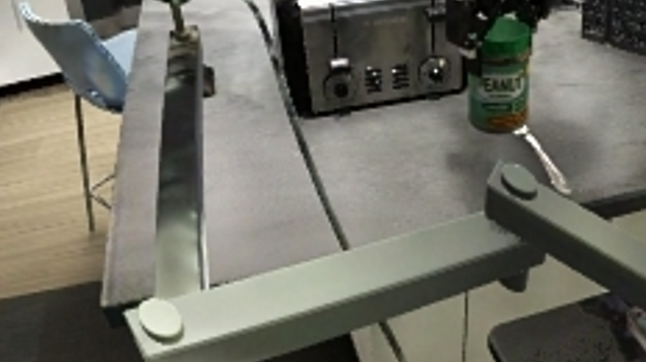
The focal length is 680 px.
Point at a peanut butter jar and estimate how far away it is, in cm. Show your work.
Pixel: (510, 82)
Edge pixels: (467, 91), (528, 91)
Span in the image = 528 - 467 = 61 px
Actual span ~ 7.1 cm
Depth = focal length * actual span / span in the image = 680 * 7.1 / 61 = 79.1 cm
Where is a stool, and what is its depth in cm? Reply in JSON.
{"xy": [79, 57], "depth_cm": 162.8}
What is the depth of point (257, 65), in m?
1.133
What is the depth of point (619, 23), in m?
1.113
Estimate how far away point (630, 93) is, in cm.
101.5
